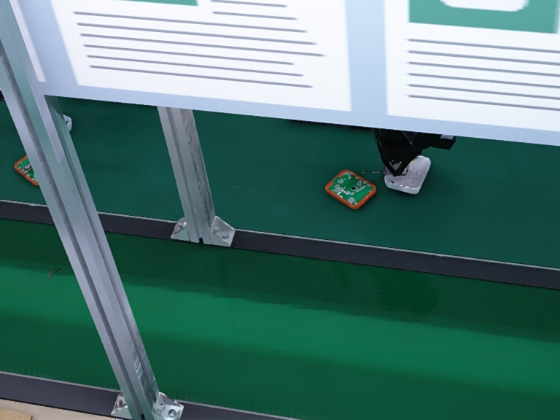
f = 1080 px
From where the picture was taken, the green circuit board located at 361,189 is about 1.9 m away.
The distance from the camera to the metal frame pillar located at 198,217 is 1.9 m.
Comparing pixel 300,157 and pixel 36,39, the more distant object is pixel 300,157.
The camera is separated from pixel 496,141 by 2.0 m.
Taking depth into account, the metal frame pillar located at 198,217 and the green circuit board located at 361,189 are 0.3 m apart.
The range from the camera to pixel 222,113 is 2.1 m.
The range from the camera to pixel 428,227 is 1.9 m.
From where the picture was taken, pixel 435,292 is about 1.8 m away.
